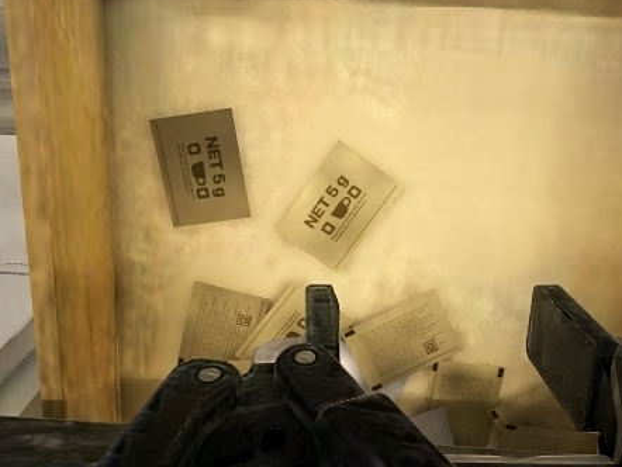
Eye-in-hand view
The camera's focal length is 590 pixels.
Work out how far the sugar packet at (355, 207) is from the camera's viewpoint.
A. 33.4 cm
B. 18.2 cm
A.
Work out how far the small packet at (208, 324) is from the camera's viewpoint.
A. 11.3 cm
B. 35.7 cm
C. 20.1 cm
B.
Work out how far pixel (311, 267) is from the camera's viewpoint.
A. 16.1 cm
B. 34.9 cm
B.
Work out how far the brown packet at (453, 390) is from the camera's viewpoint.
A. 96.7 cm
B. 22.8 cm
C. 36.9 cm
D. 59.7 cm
C.
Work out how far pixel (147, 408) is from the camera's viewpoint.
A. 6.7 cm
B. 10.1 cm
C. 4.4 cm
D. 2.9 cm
B.
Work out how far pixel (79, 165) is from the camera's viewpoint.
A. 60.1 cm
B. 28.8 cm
B.
